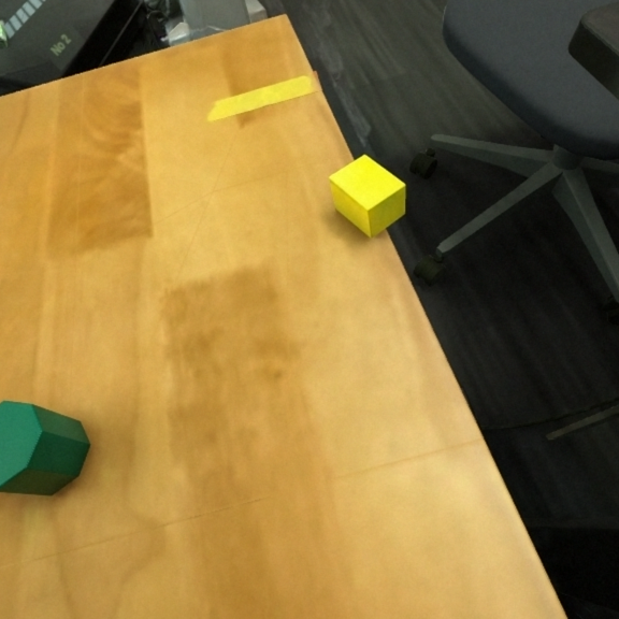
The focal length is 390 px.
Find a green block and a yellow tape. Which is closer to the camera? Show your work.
Green block: at (27, 444), depth ≈ 17.2 cm
Yellow tape: at (302, 83), depth ≈ 32.4 cm
Depths: 17.2 < 32.4
Closer: green block
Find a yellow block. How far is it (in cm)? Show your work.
Position in the image: (368, 201)
Edge pixels: (339, 170), (397, 219)
Size in pixels = √((397 − 339)² + (219 − 170)²) = 76 px
Real size ≈ 4.6 cm
Depth = focal length × real size ÷ size in pixels = 390 × 4.6 ÷ 76 = 23.6 cm
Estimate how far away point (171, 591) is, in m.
0.172
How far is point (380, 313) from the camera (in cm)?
21.9
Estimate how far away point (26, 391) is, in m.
0.228
